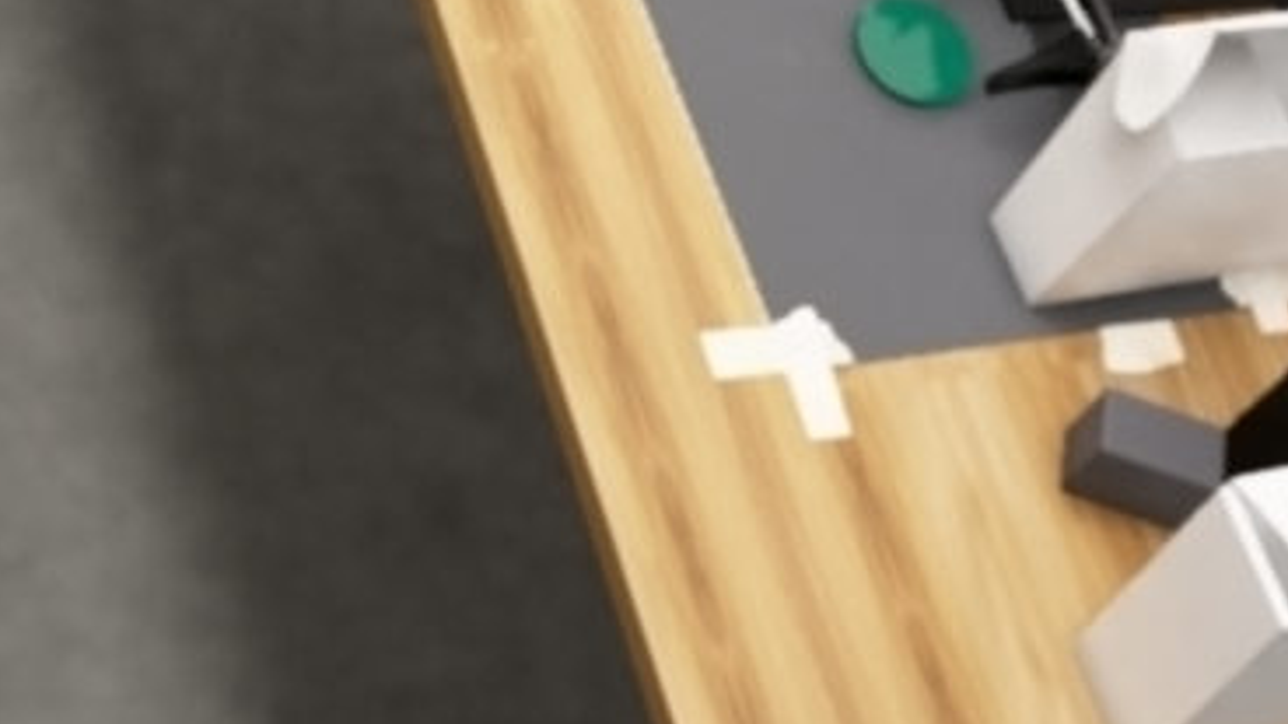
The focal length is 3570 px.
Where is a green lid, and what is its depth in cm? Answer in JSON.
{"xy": [911, 43], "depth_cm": 236.3}
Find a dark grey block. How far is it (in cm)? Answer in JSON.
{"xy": [1132, 470], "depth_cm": 220.5}
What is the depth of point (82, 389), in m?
2.81
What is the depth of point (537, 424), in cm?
298.5
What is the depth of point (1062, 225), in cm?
226.1
